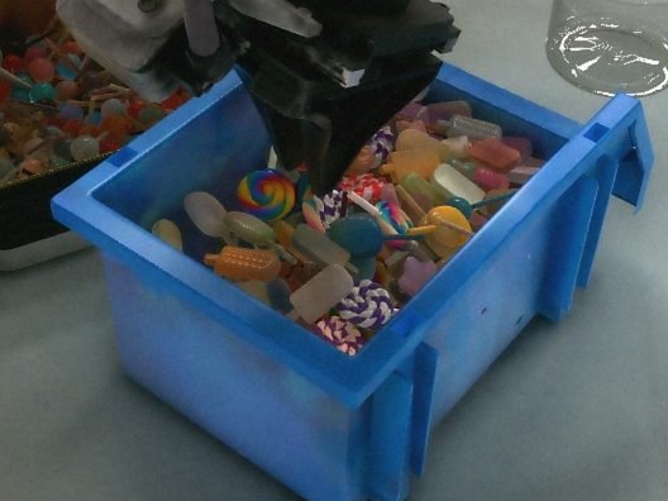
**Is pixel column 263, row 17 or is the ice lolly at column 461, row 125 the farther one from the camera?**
The ice lolly at column 461, row 125

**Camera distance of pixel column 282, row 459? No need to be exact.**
Around 20 inches

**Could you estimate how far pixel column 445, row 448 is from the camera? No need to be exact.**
Around 21 inches

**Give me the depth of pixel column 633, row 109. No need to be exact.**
Around 20 inches

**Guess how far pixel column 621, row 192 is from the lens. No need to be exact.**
Around 24 inches

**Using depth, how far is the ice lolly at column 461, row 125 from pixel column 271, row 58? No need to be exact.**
Around 8 inches

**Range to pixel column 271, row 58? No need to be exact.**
Around 17 inches

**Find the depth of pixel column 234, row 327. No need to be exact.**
Around 17 inches

